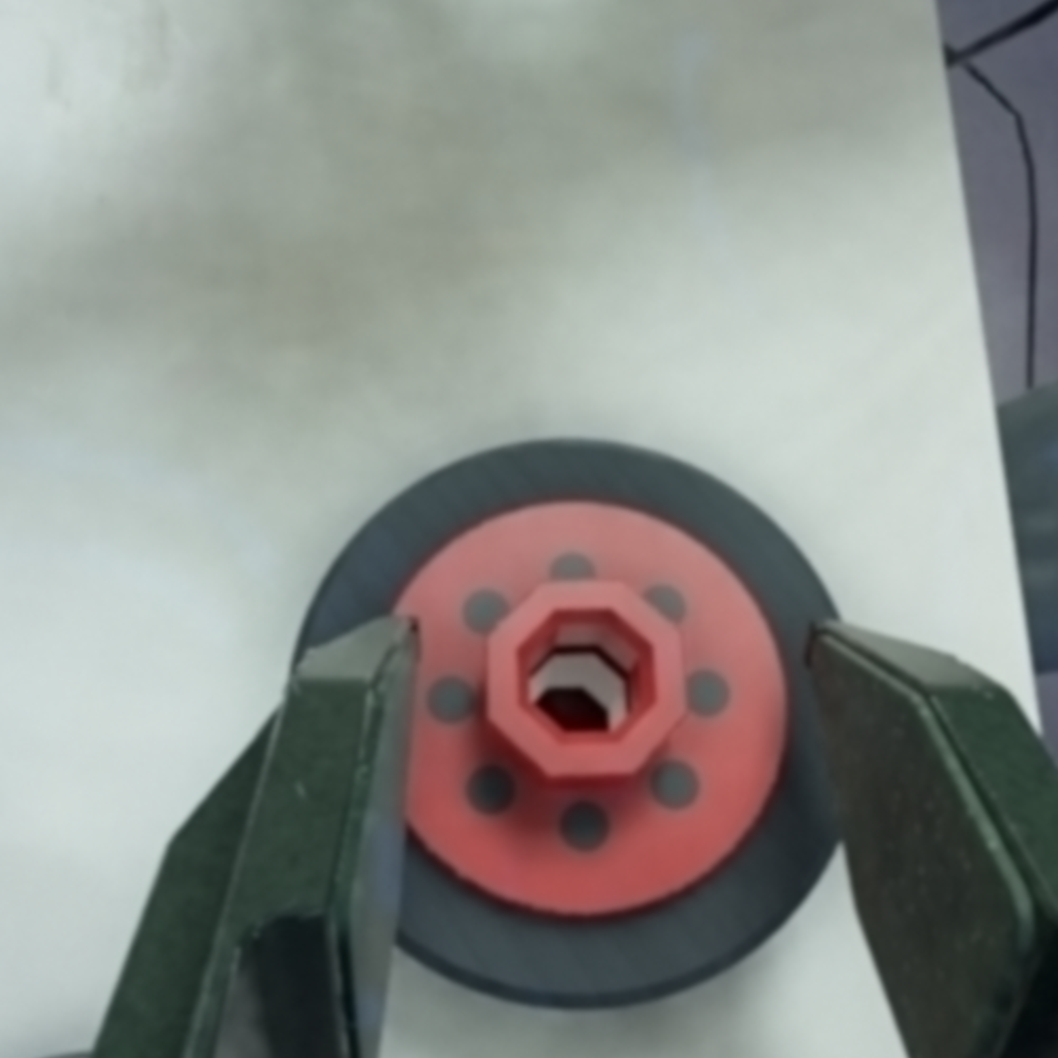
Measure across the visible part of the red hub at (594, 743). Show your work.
True span: about 5.0 cm
Edges: (577, 503), (606, 912)
Apparent span = sqrt((606 - 577)^2 + (912 - 503)^2) = 410 px
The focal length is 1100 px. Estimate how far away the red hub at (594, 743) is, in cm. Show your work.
Distance = focal length * true span / apparent span = 1100 * 5.0 / 410 = 13.4 cm
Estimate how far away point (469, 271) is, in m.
0.177
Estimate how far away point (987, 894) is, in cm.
7.9
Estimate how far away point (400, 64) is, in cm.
18.8
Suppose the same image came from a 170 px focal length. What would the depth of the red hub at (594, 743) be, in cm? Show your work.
Distance = focal length * true span / apparent span = 170 * 5.0 / 410 = 2.1 cm
